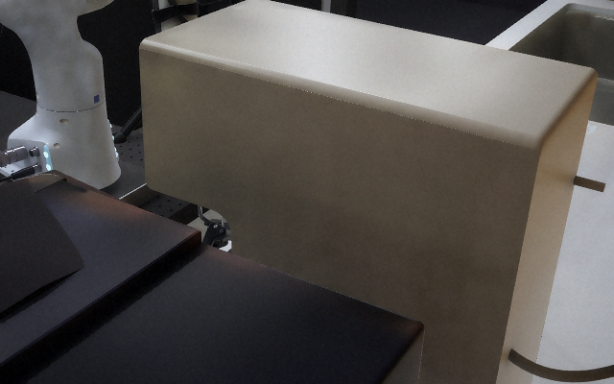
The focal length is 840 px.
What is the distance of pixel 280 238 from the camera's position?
0.677 m

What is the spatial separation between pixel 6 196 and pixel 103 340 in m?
0.156

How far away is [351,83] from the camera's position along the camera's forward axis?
609 mm

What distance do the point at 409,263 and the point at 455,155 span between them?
98mm

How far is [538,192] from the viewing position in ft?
1.875

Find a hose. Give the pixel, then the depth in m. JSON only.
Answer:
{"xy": [576, 377], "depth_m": 0.627}

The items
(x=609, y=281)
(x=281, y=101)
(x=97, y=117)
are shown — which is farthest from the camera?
(x=97, y=117)

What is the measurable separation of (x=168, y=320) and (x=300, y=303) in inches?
2.99

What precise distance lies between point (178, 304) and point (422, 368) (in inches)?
9.96

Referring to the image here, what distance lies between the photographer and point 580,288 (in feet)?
3.537

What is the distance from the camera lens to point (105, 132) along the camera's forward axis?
1406 millimetres

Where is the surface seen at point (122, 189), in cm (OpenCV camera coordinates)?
(-32.1, -0.4, 145.3)

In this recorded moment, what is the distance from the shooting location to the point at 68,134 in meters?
1.363

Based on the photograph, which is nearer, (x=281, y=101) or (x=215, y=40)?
(x=281, y=101)

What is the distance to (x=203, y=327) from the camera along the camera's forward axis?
459 mm

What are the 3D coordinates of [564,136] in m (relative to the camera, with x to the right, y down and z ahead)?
(0.187, -0.040, 0.608)

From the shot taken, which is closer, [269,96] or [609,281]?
[269,96]

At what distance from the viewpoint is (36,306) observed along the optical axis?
453 mm
